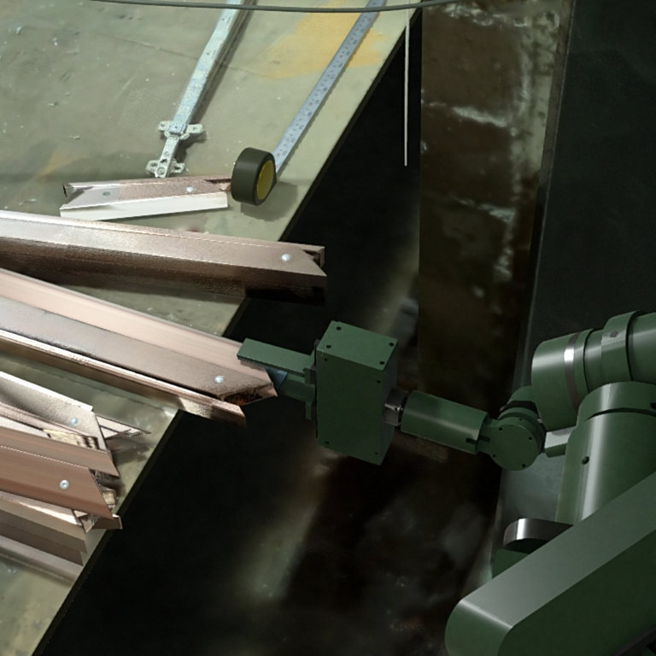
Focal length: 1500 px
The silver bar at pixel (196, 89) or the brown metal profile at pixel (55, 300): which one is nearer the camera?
The brown metal profile
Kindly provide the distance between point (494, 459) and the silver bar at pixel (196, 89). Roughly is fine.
Roughly 64 cm
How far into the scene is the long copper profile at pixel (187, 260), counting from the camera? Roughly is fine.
Roughly 160 cm
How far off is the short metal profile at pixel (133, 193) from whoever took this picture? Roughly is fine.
Roughly 171 cm
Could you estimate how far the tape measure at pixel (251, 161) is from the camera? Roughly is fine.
Roughly 168 cm
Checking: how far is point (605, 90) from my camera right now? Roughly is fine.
Roughly 157 cm
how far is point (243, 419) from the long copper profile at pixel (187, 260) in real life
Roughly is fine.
Roughly 20 cm
